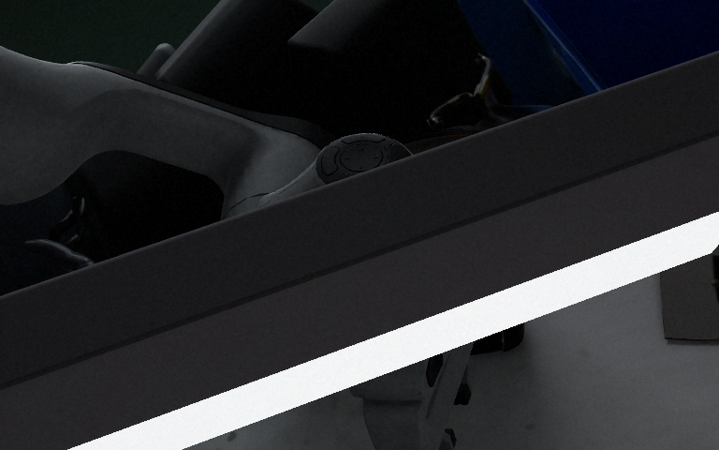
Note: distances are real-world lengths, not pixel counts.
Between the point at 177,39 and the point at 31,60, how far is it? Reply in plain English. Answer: It comes to 2.1 m.
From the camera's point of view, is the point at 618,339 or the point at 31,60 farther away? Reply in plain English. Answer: The point at 618,339 is further away.
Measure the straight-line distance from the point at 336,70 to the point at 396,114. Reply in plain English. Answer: approx 0.1 m
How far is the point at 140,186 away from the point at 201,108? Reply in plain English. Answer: Straight line: 0.8 m.
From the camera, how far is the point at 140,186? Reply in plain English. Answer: Close to 2.2 m.
